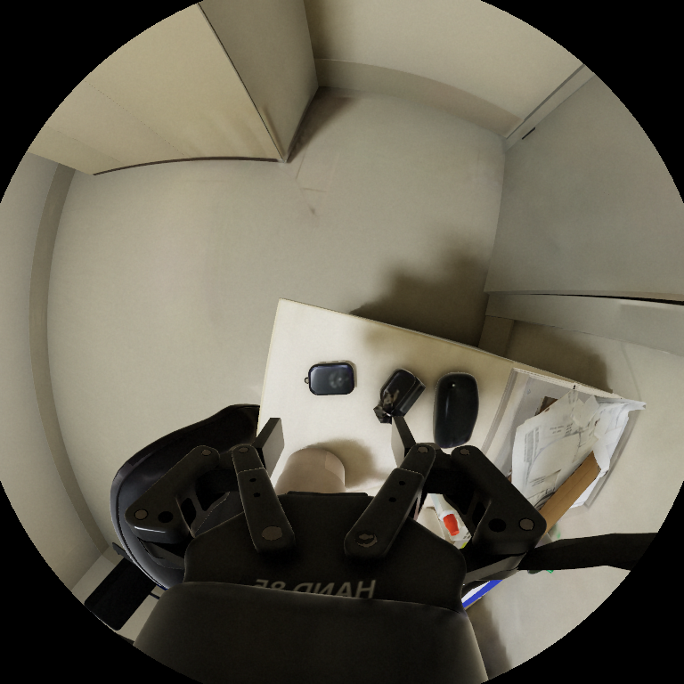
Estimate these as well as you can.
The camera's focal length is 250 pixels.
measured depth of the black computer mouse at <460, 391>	28.1 cm
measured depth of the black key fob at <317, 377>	29.9 cm
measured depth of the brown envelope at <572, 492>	26.9 cm
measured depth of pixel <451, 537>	33.3 cm
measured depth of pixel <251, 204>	96.9 cm
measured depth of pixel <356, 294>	102.0 cm
